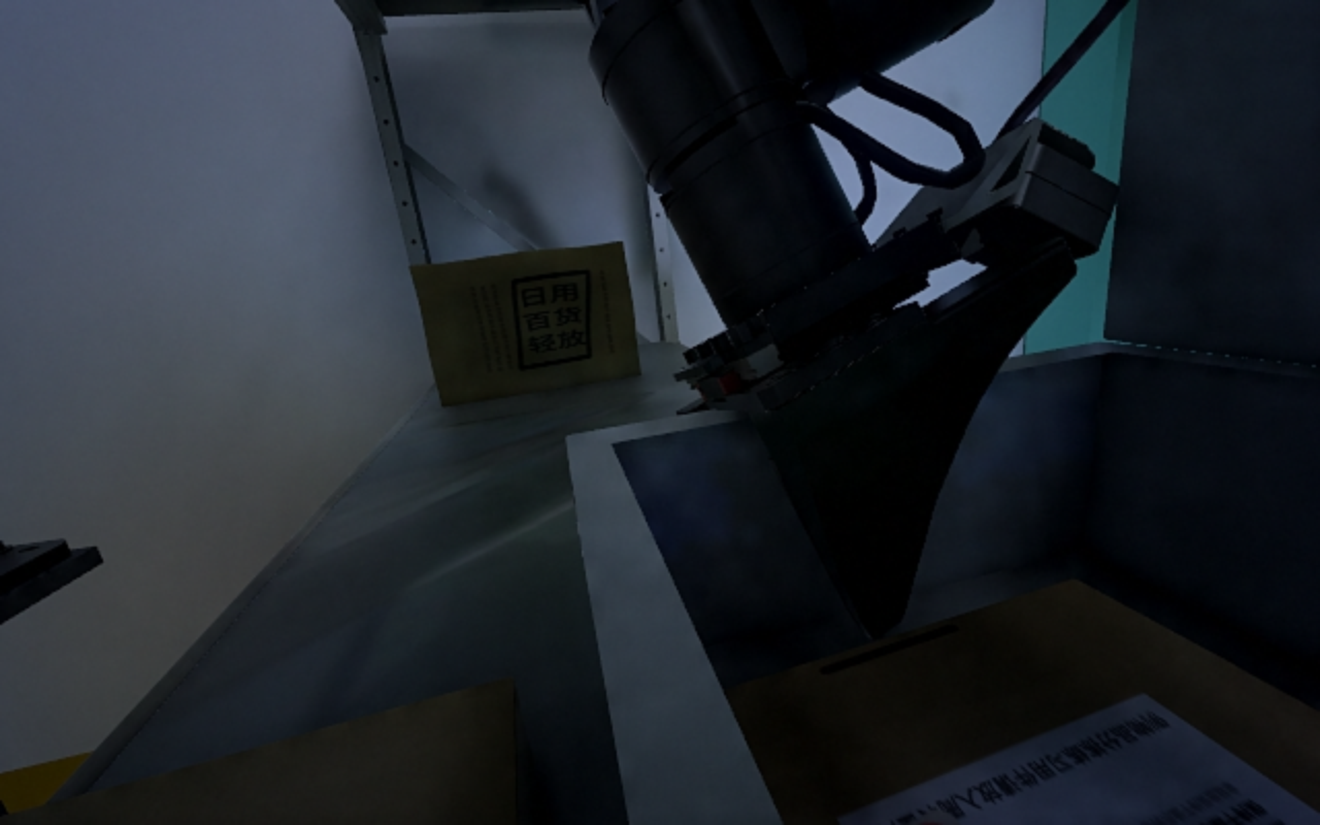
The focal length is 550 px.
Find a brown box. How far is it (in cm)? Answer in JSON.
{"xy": [518, 328], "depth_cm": 65.2}
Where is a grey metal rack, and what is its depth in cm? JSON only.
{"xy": [372, 25], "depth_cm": 74.7}
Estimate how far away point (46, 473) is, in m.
0.848
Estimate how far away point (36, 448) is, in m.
0.838
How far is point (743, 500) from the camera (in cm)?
18.8
